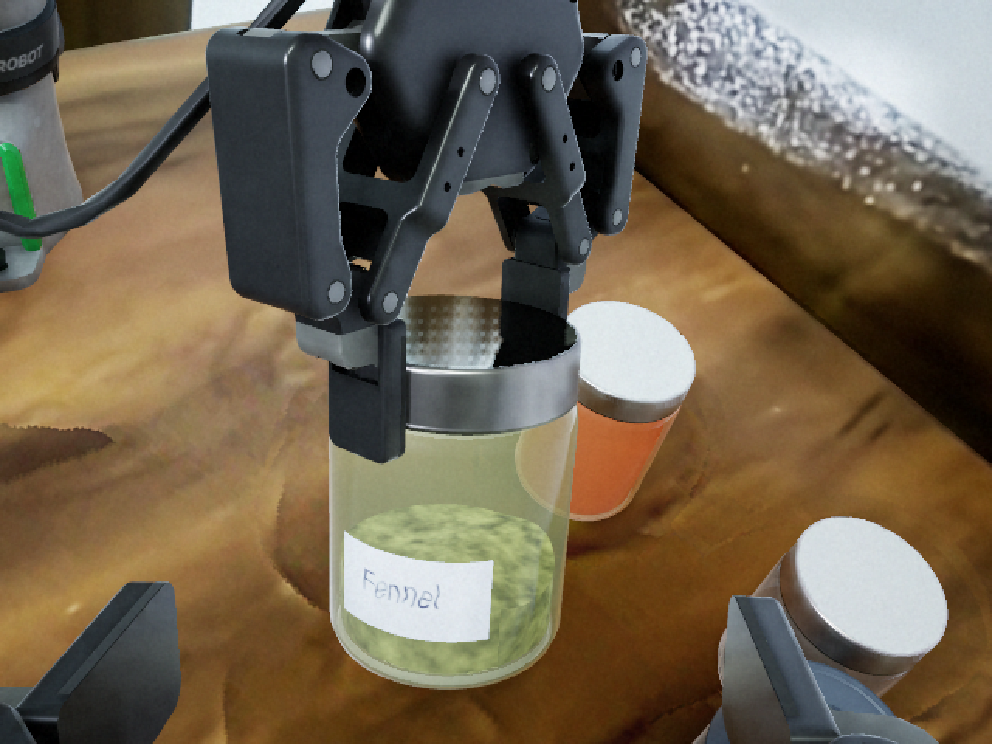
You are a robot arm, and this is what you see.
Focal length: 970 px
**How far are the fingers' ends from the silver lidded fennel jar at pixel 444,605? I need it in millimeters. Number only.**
97

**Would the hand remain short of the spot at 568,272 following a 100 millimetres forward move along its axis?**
yes

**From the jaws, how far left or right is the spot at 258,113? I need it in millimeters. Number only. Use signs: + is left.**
43

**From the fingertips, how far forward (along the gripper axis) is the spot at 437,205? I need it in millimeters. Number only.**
75

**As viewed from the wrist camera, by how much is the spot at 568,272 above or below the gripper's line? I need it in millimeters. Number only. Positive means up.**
39

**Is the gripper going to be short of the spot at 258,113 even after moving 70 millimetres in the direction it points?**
no

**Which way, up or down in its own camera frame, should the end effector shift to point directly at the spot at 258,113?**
up

